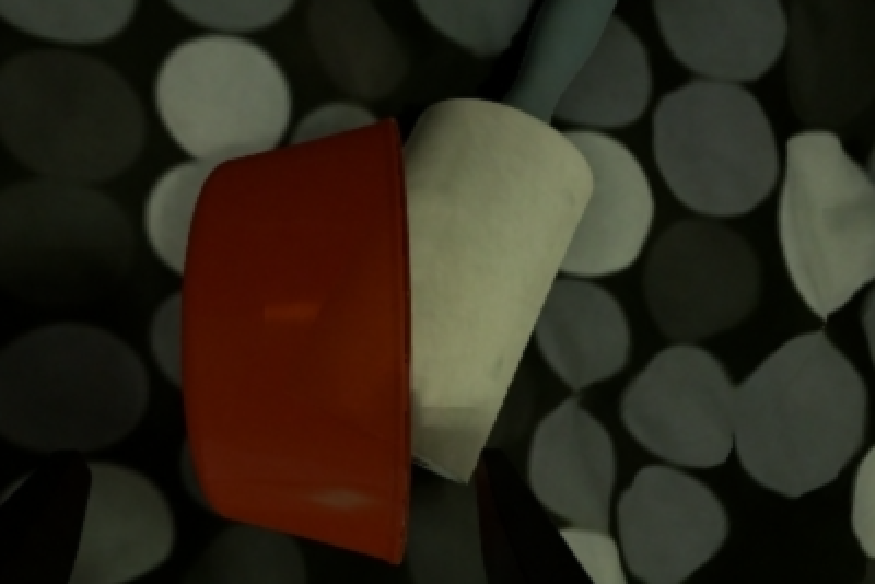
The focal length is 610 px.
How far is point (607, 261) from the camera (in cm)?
23.1
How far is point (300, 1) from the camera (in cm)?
18.5
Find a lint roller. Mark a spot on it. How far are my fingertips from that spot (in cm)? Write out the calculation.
Where the fingertips would meet: pixel (282, 463), depth: about 12.1 cm
Lint roller: pixel (526, 204), depth: about 16.9 cm
Forward = object depth - fingertip depth = 16.9 - 12.1 = 4.8 cm
Right of the fingertips: about 6.2 cm
Down from the fingertips: about -6.0 cm
Total distance = sqrt(forward^2 + right^2 + down^2) = sqrt(4.8^2 + 6.2^2 + (-6.0)^2) = 9.9 cm
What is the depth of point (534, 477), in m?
0.23
